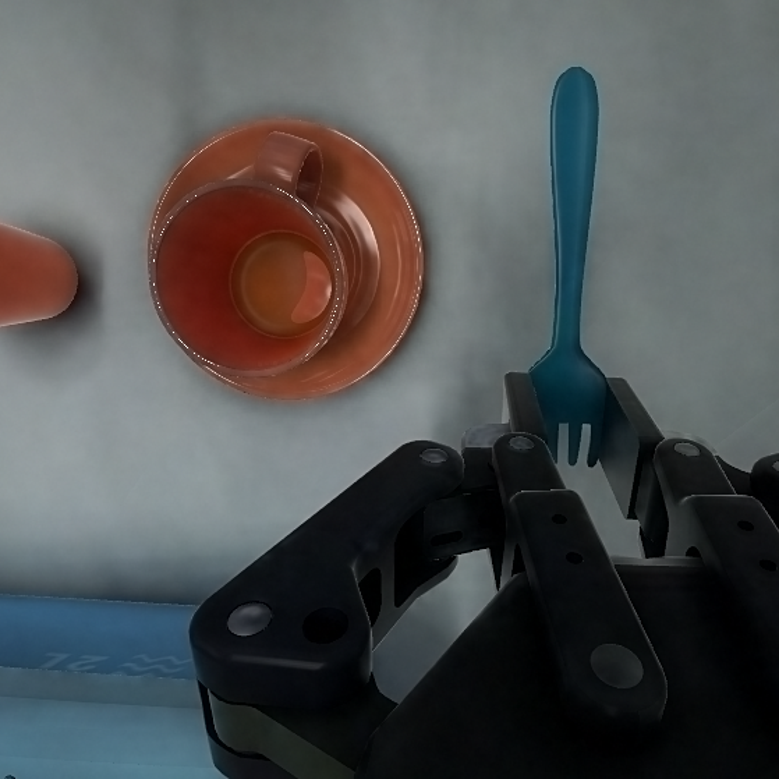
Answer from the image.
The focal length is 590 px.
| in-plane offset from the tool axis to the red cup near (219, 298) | 11.3 centimetres to the left, 1.5 centimetres up |
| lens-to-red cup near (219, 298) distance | 21.0 centimetres |
